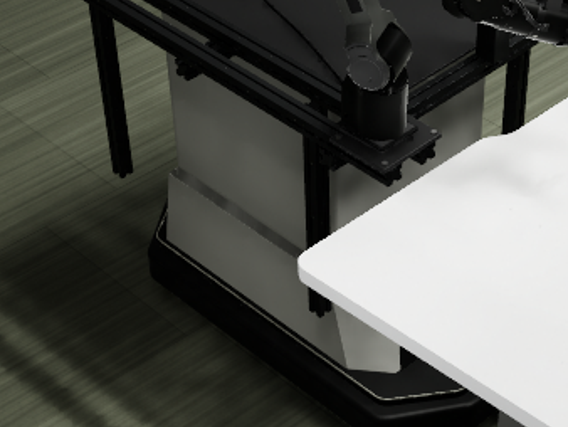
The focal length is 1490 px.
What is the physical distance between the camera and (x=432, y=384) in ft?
8.88

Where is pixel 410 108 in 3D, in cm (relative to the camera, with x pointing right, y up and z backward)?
(19.7, 16.3, -232.7)

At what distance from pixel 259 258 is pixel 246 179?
15.7 centimetres

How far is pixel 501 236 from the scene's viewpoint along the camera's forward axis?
2040mm

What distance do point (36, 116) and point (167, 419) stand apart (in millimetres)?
1115

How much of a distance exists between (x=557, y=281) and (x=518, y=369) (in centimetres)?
17.8

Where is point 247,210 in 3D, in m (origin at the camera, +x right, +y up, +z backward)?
(-0.068, 0.005, -2.832)

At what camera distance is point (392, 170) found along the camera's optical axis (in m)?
2.17

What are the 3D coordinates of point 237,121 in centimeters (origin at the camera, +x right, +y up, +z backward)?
(-8.3, 16.5, -270.8)

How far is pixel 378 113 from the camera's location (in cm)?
214.3

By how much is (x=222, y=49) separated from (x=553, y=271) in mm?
765

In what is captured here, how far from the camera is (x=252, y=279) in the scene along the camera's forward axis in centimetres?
286.7

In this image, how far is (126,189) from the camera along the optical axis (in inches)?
134.50

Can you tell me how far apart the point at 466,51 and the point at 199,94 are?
0.56m

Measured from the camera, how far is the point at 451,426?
2713 millimetres

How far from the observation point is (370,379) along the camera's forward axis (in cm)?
272.3

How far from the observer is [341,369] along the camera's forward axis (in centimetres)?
274.5
